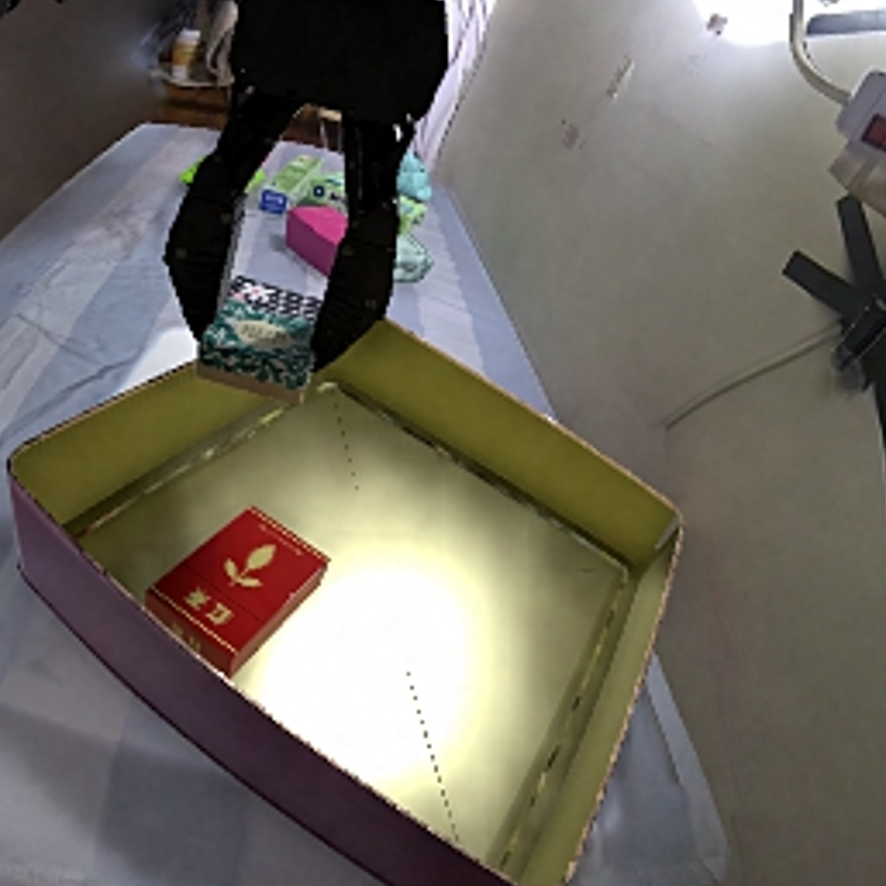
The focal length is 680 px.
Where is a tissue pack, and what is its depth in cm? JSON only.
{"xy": [280, 322], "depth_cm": 32.1}
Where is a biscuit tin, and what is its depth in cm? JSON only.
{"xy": [411, 629], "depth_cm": 36.7}
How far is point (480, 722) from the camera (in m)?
0.33
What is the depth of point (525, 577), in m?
0.43
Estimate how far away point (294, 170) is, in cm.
80.3
